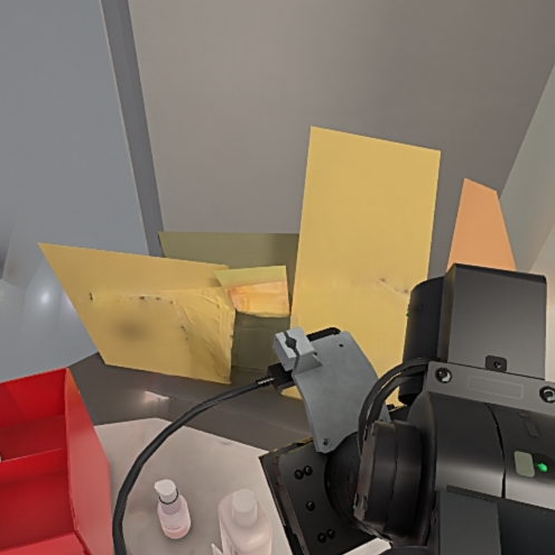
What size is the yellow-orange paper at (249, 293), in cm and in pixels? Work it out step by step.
Real size: about 11.2 cm
Edges: (227, 295), (287, 291)
Apparent size = sqrt((287 - 227)^2 + (295 - 291)^2) = 60 px
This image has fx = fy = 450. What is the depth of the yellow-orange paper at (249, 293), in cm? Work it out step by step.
Distance from the camera = focal length * real size / apparent size = 450 * 11.2 / 60 = 84.0 cm
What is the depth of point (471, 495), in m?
0.114
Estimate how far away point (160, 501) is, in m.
0.538
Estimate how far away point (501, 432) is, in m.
0.123
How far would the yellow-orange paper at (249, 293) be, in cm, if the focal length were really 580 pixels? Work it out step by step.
Distance from the camera = focal length * real size / apparent size = 580 * 11.2 / 60 = 108.3 cm
